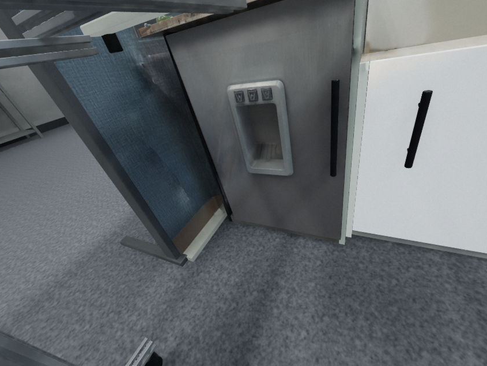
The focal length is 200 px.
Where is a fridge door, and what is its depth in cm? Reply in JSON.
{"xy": [288, 123], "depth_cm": 39.1}
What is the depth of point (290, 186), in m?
0.479
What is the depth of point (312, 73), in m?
0.325
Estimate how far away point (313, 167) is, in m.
0.425
